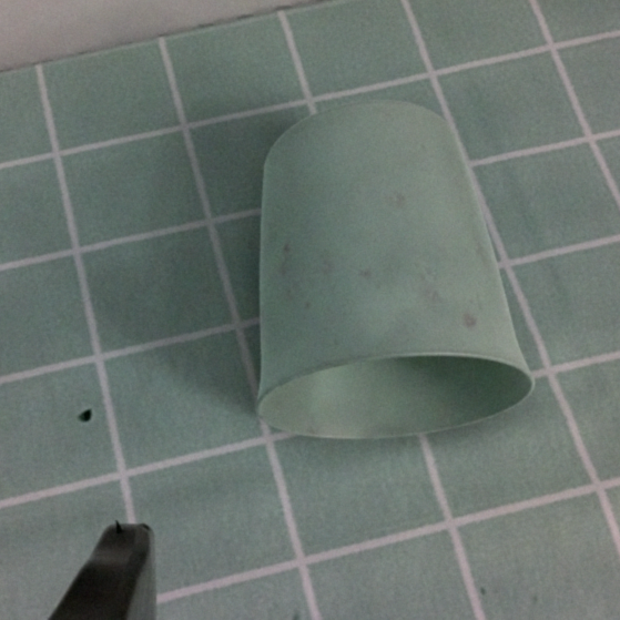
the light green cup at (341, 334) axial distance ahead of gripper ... 0.093 m.
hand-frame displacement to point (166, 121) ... 0.050 m to the left, 0.043 m up, 0.212 m forward.
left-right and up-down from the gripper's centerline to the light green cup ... 0.006 m to the left, 0.002 m up.
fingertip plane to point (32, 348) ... 0.162 m.
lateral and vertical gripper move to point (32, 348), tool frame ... 0.095 m to the left, 0.026 m down.
